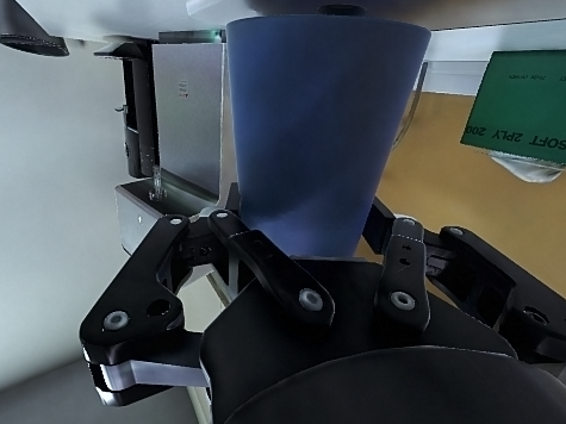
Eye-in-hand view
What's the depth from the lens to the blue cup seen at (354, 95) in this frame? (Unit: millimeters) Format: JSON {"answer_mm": 91}
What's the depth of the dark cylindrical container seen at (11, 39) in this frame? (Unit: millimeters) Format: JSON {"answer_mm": 664}
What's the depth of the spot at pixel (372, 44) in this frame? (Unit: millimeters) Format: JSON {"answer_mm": 83}
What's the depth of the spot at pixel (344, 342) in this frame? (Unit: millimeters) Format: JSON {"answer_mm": 73}
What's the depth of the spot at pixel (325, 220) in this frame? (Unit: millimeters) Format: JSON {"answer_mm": 121}
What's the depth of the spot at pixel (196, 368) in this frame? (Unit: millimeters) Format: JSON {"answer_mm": 69}
